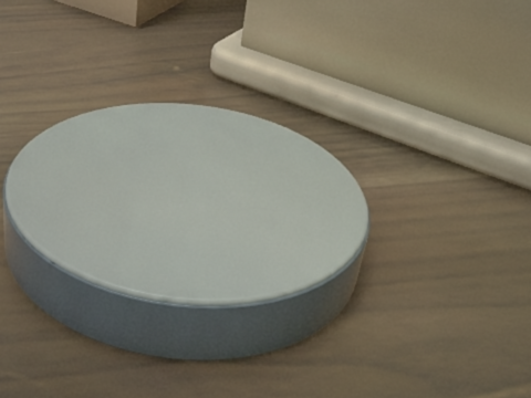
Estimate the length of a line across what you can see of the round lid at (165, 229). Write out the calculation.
Physical size ~ 8.0 cm
Endpoints: (3, 209), (363, 254)
Apparent size = sqrt((363 - 3)**2 + (254 - 209)**2) = 363 px
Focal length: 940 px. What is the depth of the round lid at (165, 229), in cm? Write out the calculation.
Distance from the camera = focal length * physical size / apparent size = 940 * 8.0 / 363 = 20.7 cm
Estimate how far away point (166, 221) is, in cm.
21.0
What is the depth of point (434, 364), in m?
0.204
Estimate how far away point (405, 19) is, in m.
0.269
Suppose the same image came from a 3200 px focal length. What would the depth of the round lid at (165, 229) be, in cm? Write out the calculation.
Distance from the camera = focal length * physical size / apparent size = 3200 * 8.0 / 363 = 70.5 cm
